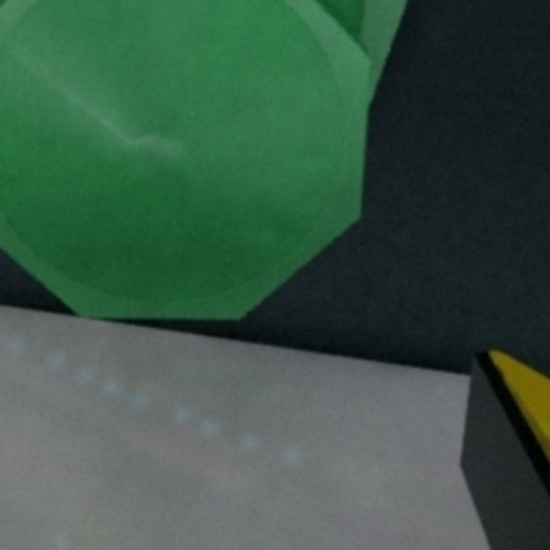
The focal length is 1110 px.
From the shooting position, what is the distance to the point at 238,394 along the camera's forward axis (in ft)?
0.88

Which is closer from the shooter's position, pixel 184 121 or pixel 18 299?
pixel 184 121

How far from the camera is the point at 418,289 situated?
29.3cm

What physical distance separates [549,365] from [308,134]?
0.536 feet

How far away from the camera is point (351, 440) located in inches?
10.32

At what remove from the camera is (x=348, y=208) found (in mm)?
174

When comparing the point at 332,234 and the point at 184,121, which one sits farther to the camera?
the point at 332,234

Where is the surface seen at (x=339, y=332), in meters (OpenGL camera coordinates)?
(0.017, -0.015, -0.297)

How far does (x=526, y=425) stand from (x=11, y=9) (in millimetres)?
90

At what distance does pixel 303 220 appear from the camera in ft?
0.57

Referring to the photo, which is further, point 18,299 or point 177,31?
point 18,299

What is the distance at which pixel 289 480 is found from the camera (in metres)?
0.24

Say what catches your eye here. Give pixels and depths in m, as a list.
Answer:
- green container [189, 42]: 0.154 m

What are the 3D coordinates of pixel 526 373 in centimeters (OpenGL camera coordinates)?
(2.9, -1.1, -13.1)

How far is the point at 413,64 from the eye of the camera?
26.5cm

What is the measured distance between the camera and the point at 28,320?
279 mm

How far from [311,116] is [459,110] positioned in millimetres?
116

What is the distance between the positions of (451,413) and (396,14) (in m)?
0.10
